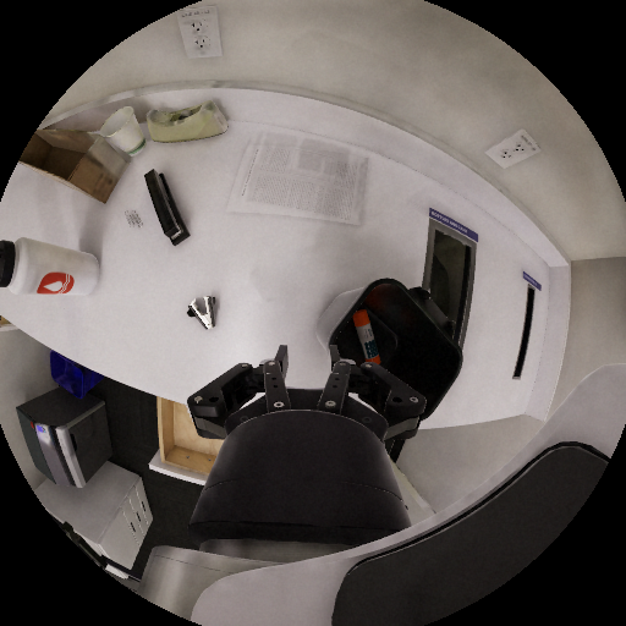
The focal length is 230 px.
the printed paper sheet at pixel [283, 182] depth (from camera): 378 mm
line length the printed paper sheet at pixel [283, 182] to the cardboard box at pixel [99, 180]: 393 mm
closest between the spot at [351, 385] and the cardboard box at pixel [99, 180]: the spot at [351, 385]
the white water bottle at pixel [60, 272] camera distance: 208 mm
the black staple remover at pixel [209, 316] camera distance: 357 mm
the white water bottle at pixel [60, 272] / the black stapler at pixel [179, 235] distance: 239 mm
